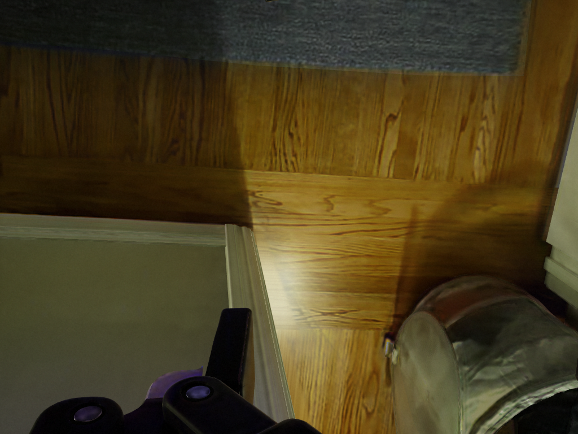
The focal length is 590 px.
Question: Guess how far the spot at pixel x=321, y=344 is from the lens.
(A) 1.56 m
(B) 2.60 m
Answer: (A) 1.56 m

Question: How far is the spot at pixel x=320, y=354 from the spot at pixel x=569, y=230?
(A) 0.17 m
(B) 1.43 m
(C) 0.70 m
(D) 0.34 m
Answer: (C) 0.70 m

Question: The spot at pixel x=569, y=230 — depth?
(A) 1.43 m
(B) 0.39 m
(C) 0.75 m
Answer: (A) 1.43 m

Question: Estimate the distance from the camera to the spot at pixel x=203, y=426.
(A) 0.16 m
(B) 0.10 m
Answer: (B) 0.10 m

